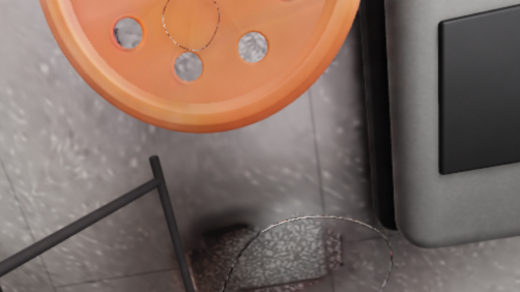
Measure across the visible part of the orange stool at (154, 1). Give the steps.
True span ≈ 27.2 cm
Edges: (39, 1), (359, 1)
Span in pixels = 359 - 39 = 320 px
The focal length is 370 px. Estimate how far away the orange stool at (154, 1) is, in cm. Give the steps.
Distance = focal length * true span / span in pixels = 370 * 27.2 / 320 = 31.4 cm
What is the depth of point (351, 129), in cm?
67.5
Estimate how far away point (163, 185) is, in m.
0.709
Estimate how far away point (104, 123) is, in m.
0.692
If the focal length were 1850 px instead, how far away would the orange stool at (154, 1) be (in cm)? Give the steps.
Distance = focal length * true span / span in pixels = 1850 * 27.2 / 320 = 157.2 cm
